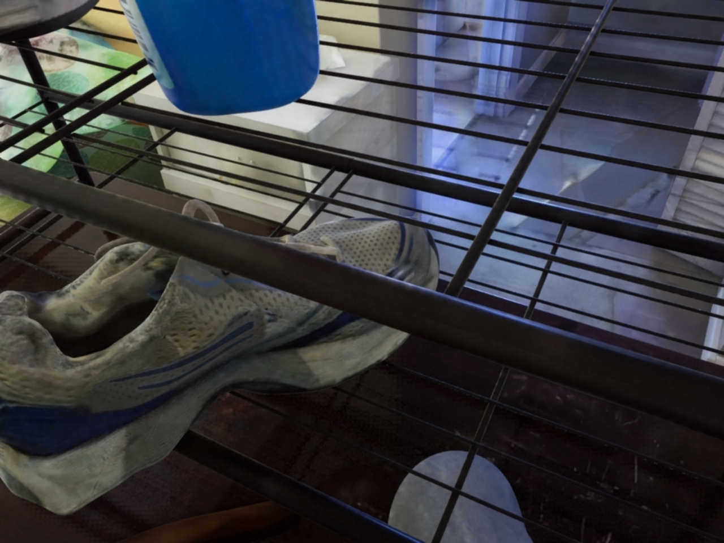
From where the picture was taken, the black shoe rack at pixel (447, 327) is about 15.3 cm away.
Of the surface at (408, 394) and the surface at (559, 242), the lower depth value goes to the surface at (559, 242).
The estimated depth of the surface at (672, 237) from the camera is 42.4 cm.
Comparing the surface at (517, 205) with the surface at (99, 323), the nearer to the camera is the surface at (99, 323).
